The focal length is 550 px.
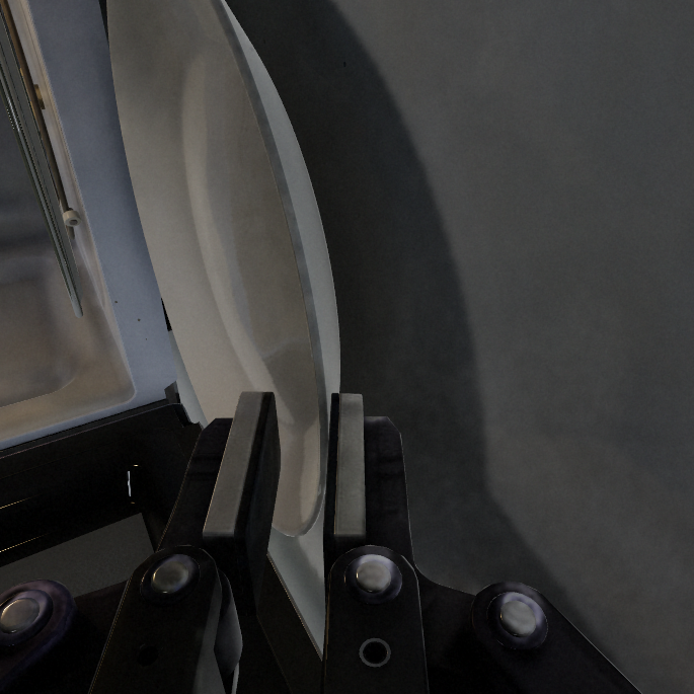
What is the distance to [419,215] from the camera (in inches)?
3.96

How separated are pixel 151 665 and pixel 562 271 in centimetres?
7.1

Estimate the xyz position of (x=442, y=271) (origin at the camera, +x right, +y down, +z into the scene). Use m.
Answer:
(0.017, -0.014, 0.099)

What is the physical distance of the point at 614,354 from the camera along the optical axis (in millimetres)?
72

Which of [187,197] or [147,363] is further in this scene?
[147,363]

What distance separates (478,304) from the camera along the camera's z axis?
0.093m

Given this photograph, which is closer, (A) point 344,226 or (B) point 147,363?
(A) point 344,226

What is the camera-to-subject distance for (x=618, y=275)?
0.068 metres

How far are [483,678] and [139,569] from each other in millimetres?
47

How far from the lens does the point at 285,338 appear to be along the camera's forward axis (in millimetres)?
174

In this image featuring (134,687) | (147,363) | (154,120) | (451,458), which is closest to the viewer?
(134,687)

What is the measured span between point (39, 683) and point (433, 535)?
0.087m

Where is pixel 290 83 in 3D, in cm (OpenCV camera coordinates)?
(-1.3, -6.2, 13.2)

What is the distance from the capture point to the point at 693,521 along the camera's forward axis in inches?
2.68

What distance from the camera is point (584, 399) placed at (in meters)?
0.078

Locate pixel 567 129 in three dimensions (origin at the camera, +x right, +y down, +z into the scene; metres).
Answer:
(0.027, -0.027, 0.068)

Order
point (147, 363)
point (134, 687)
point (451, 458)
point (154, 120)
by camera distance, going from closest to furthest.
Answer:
point (134, 687) < point (451, 458) < point (154, 120) < point (147, 363)

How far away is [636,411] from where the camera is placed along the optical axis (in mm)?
71

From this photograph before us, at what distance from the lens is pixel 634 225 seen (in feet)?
0.210

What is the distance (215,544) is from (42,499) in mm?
240

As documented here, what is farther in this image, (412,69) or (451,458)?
(451,458)

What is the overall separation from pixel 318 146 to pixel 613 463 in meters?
0.092

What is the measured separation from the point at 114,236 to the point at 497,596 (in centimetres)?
26.1
